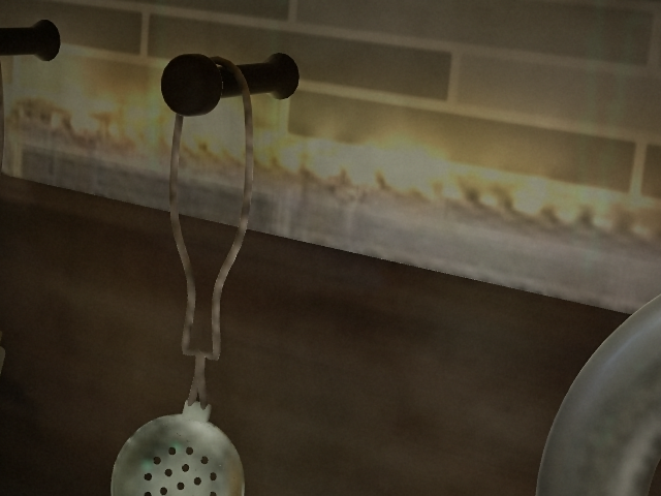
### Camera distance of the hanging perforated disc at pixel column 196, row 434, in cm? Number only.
41.8

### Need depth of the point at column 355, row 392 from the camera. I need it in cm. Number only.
45.2

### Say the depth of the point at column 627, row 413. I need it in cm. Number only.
23.6

